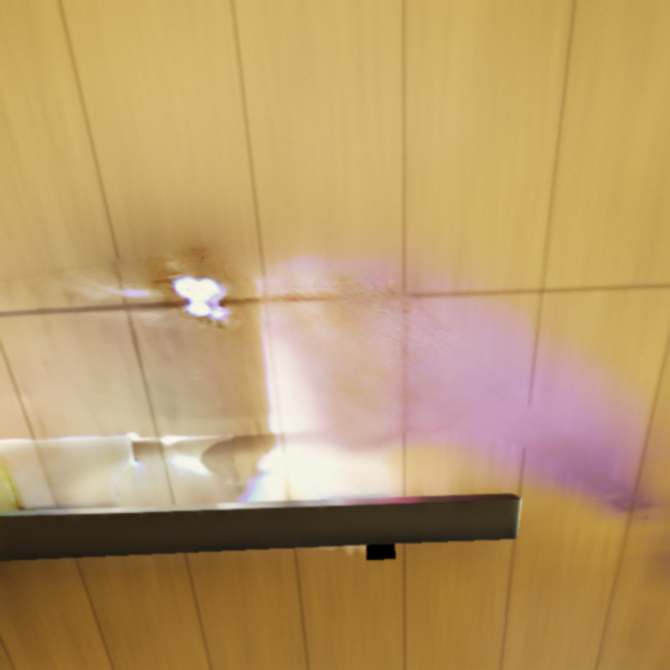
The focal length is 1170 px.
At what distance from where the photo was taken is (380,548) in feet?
3.207

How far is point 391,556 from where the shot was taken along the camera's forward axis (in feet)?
3.236

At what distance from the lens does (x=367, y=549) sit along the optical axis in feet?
3.209

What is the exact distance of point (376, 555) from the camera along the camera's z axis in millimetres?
985
